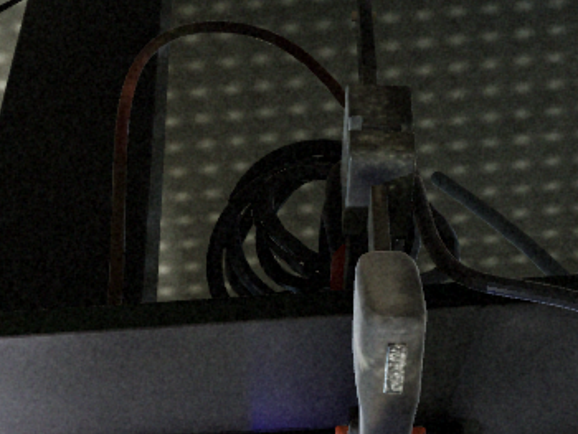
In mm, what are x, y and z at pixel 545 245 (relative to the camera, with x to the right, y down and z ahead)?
(234, 26, 1349)

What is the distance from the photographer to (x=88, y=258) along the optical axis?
62.4cm

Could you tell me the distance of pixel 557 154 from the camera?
1.298 metres

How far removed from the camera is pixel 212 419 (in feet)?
1.546

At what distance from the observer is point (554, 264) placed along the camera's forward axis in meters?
1.092

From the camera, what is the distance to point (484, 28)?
4.033 feet

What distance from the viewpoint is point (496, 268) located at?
135.9cm

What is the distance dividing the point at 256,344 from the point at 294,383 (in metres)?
0.020

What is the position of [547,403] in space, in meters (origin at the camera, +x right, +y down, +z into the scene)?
(0.083, 0.060, 0.473)

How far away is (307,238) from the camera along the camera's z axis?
4.366ft

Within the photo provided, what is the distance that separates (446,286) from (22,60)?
398 millimetres

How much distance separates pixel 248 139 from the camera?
127.3cm

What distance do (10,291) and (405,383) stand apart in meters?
0.242

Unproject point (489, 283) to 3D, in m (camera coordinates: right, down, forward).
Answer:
(0.061, 0.020, 0.449)

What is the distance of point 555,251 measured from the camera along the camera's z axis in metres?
1.353
